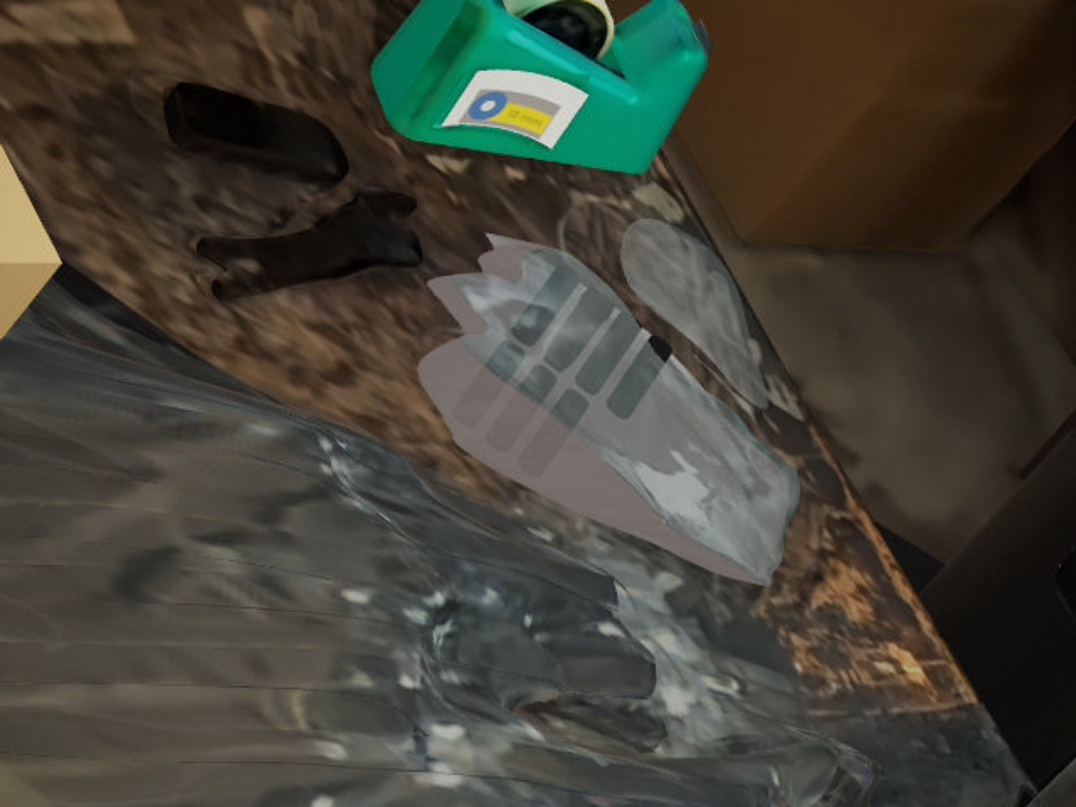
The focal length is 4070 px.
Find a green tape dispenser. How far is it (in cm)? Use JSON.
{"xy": [629, 86], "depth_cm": 256.3}
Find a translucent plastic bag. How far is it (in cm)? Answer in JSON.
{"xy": [553, 358], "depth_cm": 241.7}
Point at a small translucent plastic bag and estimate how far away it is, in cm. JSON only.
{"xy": [673, 284], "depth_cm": 254.5}
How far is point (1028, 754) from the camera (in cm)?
289.3
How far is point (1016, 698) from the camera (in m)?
2.857
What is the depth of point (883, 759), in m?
2.382
